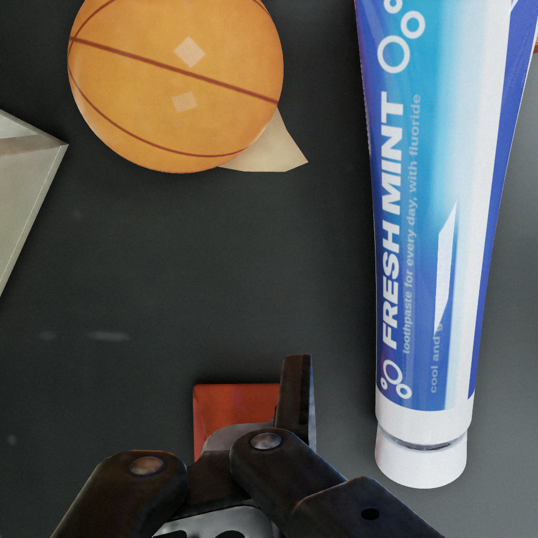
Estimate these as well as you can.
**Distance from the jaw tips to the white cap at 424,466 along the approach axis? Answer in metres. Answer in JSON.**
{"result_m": 0.06}

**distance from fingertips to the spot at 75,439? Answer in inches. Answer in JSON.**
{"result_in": 7}

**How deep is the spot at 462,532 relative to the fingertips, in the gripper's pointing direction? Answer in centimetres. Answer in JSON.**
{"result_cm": 9}

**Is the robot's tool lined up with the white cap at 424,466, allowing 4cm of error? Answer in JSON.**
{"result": false}

